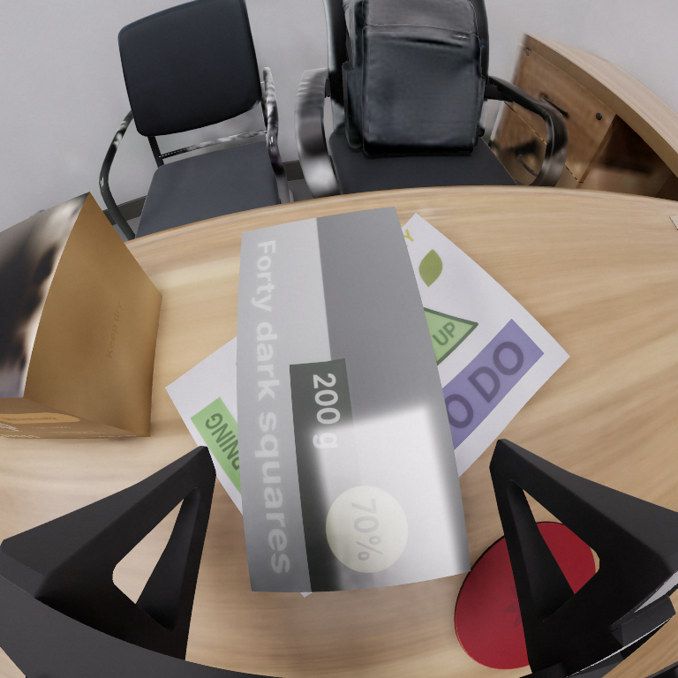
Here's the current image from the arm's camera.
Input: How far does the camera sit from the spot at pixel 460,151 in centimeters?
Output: around 75.7 cm
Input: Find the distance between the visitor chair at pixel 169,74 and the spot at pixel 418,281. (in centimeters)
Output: around 100.0 cm
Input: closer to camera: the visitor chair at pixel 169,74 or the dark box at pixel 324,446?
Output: the dark box
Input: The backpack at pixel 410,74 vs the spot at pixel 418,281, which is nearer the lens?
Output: the spot at pixel 418,281
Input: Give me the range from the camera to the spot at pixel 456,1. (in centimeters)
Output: around 45.6 cm
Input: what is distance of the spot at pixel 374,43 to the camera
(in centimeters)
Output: around 53.8 cm
